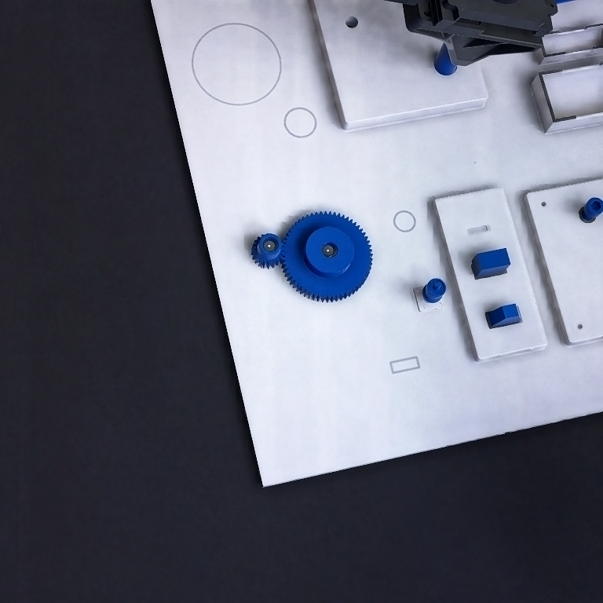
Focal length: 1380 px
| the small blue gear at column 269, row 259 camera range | 924mm. |
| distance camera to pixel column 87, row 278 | 923mm. |
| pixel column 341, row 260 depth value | 920mm. |
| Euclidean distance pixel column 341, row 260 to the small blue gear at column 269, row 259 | 48mm. |
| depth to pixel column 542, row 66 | 1002mm. |
